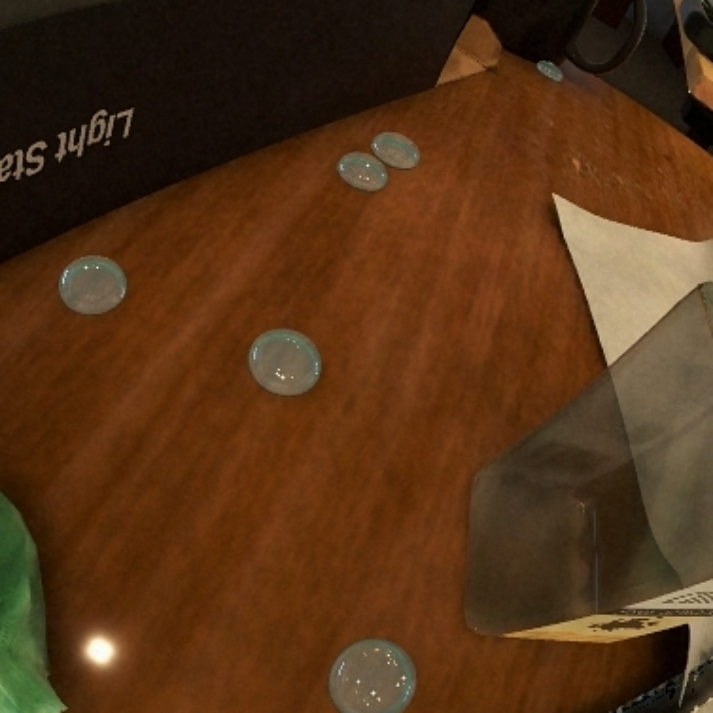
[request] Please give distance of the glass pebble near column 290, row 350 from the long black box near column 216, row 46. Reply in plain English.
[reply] A string stretched from the glass pebble near column 290, row 350 to the long black box near column 216, row 46 would measure 0.08m.
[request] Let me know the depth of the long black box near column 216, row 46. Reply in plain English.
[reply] The camera sees the long black box near column 216, row 46 at a depth of 0.12m.
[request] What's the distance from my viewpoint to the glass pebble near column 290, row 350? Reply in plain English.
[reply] The scene depth at the glass pebble near column 290, row 350 is 0.13m.
